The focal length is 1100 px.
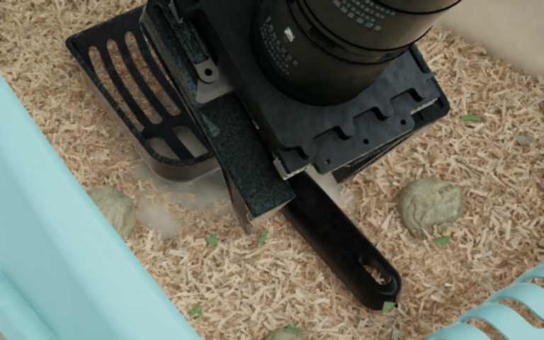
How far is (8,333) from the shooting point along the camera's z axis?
0.407m

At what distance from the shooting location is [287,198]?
461 mm

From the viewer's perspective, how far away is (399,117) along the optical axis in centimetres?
46.6

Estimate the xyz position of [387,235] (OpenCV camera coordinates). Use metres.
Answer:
(0.056, 0.032, 0.531)

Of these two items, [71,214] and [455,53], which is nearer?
[71,214]

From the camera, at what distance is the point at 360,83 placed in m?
0.431

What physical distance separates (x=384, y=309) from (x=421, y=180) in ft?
0.253

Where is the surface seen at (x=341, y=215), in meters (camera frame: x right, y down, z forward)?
(0.033, 0.022, 0.524)

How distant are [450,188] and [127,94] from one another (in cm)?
18.8

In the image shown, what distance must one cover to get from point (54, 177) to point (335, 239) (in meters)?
0.171

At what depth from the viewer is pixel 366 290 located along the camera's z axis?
0.500 meters

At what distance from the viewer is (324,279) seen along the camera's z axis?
52.7 centimetres

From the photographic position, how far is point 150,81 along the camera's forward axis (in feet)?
2.043

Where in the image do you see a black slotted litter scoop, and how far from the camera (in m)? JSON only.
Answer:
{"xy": [96, 35], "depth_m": 0.601}

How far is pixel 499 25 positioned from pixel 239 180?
21.8 centimetres

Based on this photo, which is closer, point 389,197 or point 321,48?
point 321,48

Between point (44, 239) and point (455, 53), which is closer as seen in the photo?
point (44, 239)

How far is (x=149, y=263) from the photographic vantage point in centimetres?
51.5
